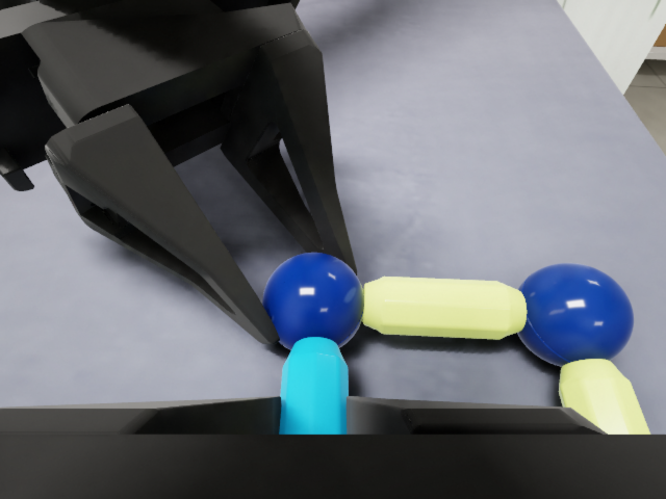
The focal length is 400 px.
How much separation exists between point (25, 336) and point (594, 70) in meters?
0.361

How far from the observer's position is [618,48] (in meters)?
0.529

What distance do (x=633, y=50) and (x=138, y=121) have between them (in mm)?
665

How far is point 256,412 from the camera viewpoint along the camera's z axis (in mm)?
77

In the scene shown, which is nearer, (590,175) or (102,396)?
(102,396)

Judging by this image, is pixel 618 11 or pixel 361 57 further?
pixel 618 11

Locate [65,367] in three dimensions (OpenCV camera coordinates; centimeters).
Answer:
(-9.3, 4.1, 13.9)

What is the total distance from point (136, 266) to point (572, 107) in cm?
26.3

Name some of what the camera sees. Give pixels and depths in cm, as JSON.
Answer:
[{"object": "yellow stick", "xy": [446, 297], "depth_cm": 12.5}, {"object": "dark blue ball", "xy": [553, 329], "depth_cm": 12.0}]

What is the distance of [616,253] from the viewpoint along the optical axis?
0.171 m

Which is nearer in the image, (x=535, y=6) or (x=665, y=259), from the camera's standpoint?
(x=665, y=259)

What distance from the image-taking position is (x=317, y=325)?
11.9 cm

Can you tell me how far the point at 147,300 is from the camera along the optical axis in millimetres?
156

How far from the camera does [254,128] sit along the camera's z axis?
13.8 cm

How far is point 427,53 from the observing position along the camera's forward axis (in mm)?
296

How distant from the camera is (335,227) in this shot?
13.3cm

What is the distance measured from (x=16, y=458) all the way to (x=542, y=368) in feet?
0.481

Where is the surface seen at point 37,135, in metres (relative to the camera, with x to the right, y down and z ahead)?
(-0.093, -0.036, 0.125)
